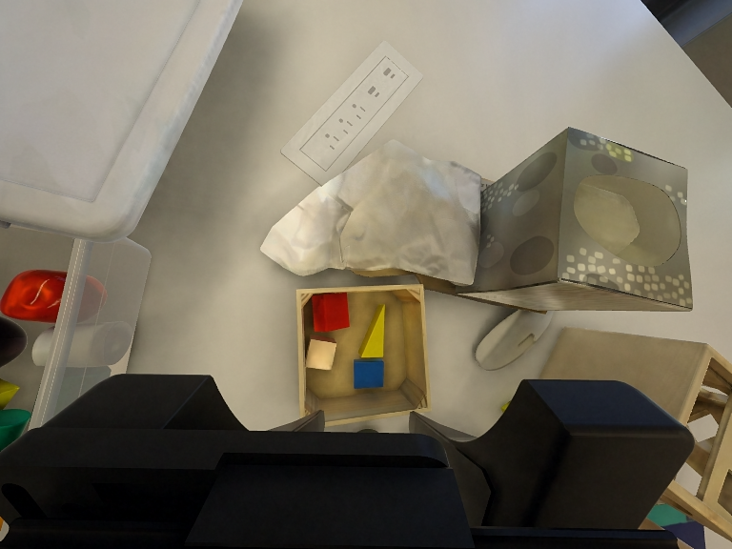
Prompt: please estimate depth for the red toy at [328, 304]
Use cm.
Response: about 27.1 centimetres

Prompt: Tell me the distance from the camera to the blue block at [374, 376]. Use cm.
Response: about 29.3 centimetres

Prompt: Between the yellow block at [370, 348] and the silver tissue box at [550, 235], how far is it? Use cm.
Response: about 19.7 centimetres

Prompt: For the silver tissue box at [550, 235] and the wooden cube at [322, 355], which is farther from the camera?
Response: the wooden cube

Prompt: How far into the scene is the crumpled sheet at [389, 209], counting from the camera? Use cm.
Response: about 26.8 centimetres

Prompt: Guess how far the yellow block at [370, 348] is from the lens. Use cm.
Response: about 28.5 centimetres

Prompt: Measure how far the wooden cube at [322, 355] and the red toy at [328, 304] are from each other. Use cm.
Response: about 5.5 centimetres

Prompt: Roughly how far is the blue block at [374, 376] from the crumpled sheet at [389, 209] in the actual scene? Use cm.
Response: about 18.8 centimetres

